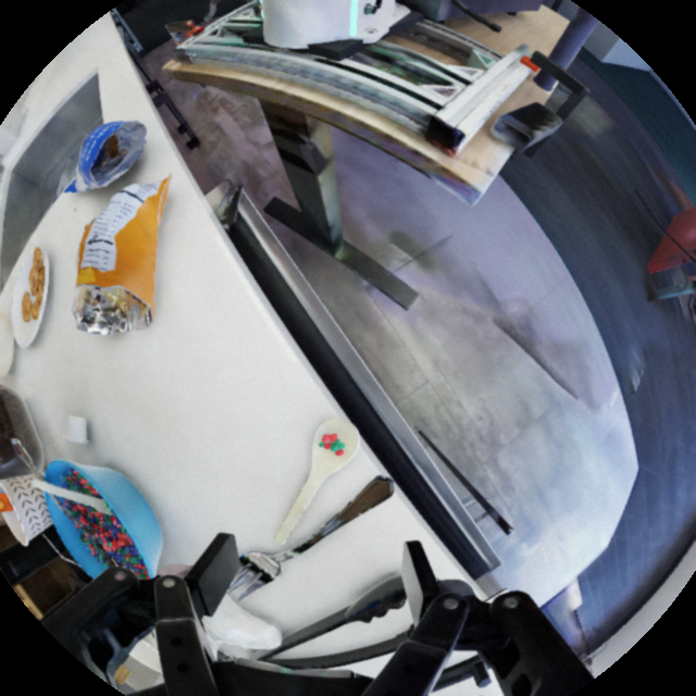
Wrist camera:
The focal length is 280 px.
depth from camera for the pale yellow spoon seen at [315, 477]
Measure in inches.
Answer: Looks like 8.4 in.
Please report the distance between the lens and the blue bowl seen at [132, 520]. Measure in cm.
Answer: Maybe 17.1 cm.
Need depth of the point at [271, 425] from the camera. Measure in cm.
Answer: Roughly 22.3 cm from the viewpoint.
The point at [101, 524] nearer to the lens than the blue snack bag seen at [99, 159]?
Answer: yes
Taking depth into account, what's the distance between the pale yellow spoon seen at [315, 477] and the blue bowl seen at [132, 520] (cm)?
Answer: Somewhere around 18.1 cm.
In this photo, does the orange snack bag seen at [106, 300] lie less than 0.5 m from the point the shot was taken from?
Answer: yes
